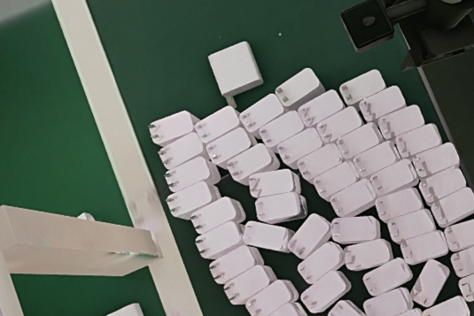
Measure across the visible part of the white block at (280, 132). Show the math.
Actual size ≈ 5.1 cm
Edges: (264, 143), (301, 120)
Size in the image = √((301 - 264)² + (143 - 120)²) = 44 px
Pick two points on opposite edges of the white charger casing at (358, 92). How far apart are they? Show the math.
Actual size ≈ 5.0 cm
Edges: (344, 100), (383, 81)
Size in the image = √((383 - 344)² + (100 - 81)²) = 43 px
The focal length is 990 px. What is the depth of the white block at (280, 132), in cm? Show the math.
Depth = focal length · actual size / size in the image = 990 · 5.1 / 44 = 114.8 cm
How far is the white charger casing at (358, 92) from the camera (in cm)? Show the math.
Depth = focal length · actual size / size in the image = 990 · 5.0 / 43 = 115.1 cm
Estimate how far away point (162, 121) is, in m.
1.163
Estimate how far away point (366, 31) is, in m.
0.962
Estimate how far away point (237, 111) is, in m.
1.173
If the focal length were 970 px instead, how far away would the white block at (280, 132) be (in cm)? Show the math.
Depth = focal length · actual size / size in the image = 970 · 5.1 / 44 = 112.4 cm
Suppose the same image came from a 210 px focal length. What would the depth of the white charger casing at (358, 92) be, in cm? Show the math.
Depth = focal length · actual size / size in the image = 210 · 5.0 / 43 = 24.4 cm
